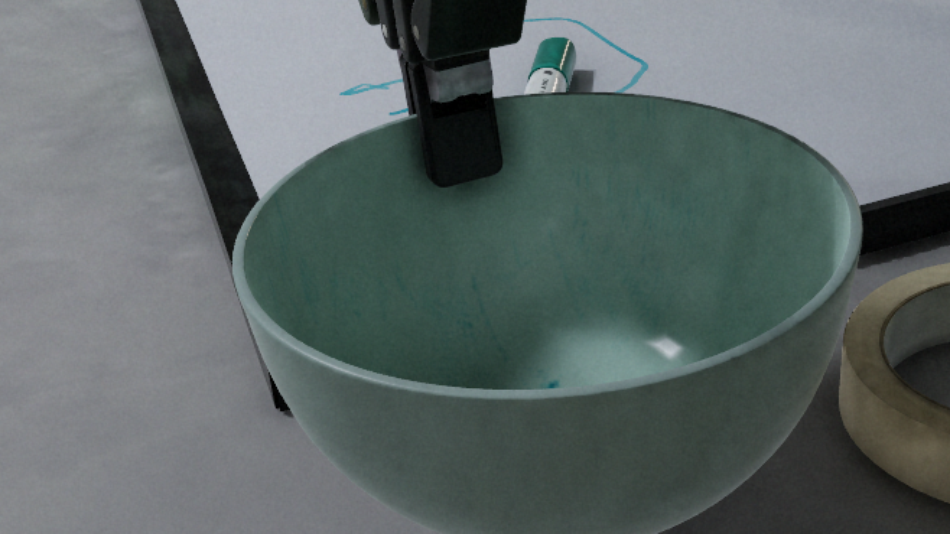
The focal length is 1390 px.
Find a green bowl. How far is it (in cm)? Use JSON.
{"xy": [469, 370], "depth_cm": 39.6}
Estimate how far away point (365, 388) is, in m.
0.283
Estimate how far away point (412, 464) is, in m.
0.291
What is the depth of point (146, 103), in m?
0.714
